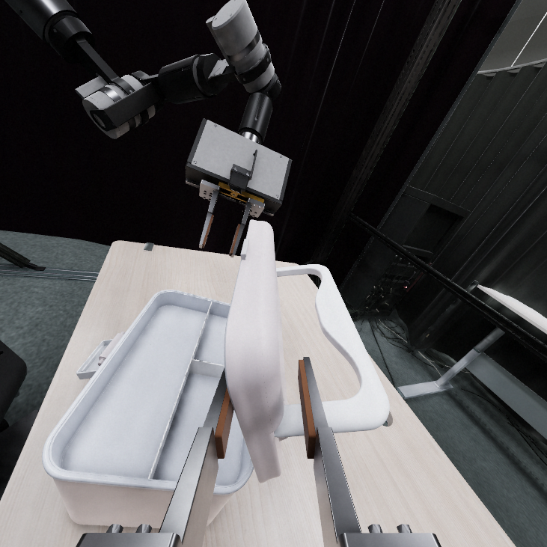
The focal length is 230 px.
**Question:** Looking at this photo, what's the depth of the spot at pixel (420,509) in inches?
**Answer:** 12.6

**Question:** Which of the spot at pixel (46,310) and the spot at pixel (276,325) is at the front, depth-wise?
**Answer:** spot at pixel (276,325)

**Question:** If I'm looking through this camera, how far away is the spot at pixel (19,159) in inches?
**Answer:** 50.0

**Question:** depth from camera for the spot at pixel (241,526)
In inches, please.
**Answer:** 9.9

